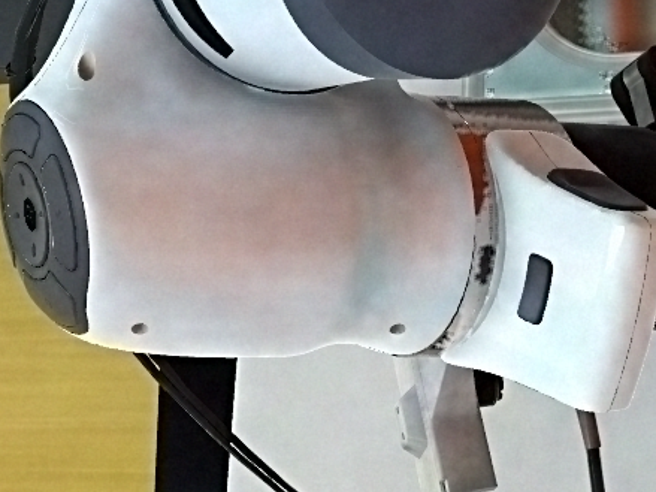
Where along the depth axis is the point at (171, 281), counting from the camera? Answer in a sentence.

Measured from the camera, the point at (171, 281) is 20.5 in away.

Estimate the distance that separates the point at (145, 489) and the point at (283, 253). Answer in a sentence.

As the crow flies, the point at (145, 489) to the point at (283, 253) is 53.7 in.

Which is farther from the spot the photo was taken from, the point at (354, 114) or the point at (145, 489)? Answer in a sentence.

Comparing the point at (354, 114) with the point at (145, 489), the object at greater depth is the point at (145, 489).

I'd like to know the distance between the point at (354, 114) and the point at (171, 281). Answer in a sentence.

A straight line from the point at (354, 114) to the point at (171, 281) would be 3.4 in long.

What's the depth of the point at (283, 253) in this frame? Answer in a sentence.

The distance from the camera to the point at (283, 253) is 20.9 in.

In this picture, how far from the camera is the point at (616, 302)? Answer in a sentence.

The distance between the lens and the point at (616, 302) is 21.4 in.

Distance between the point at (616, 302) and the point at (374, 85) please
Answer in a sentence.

The estimated distance from the point at (374, 85) to the point at (616, 302) is 4.1 in.

